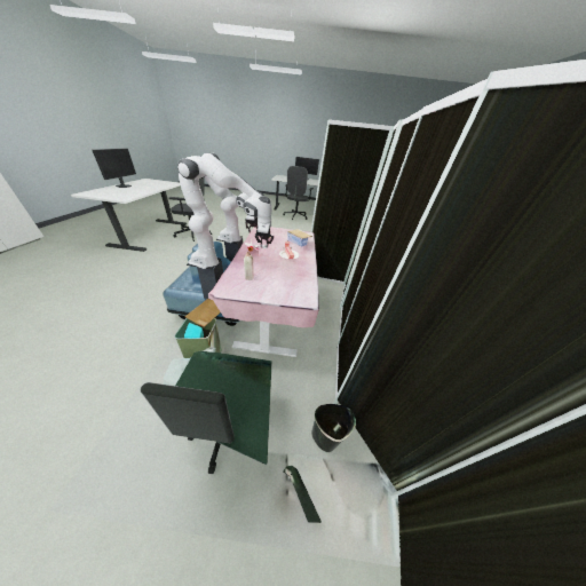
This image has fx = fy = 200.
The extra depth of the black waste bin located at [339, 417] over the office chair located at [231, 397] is 0.20 metres.
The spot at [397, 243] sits 0.93 metres from the camera.
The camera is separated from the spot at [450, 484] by 0.79 metres.
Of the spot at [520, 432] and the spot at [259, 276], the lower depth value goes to the spot at [520, 432].
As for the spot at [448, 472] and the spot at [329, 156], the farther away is the spot at [329, 156].
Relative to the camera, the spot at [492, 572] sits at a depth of 0.55 metres.
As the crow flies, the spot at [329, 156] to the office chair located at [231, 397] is 2.31 metres.
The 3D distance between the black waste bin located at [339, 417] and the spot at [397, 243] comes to 1.12 metres.
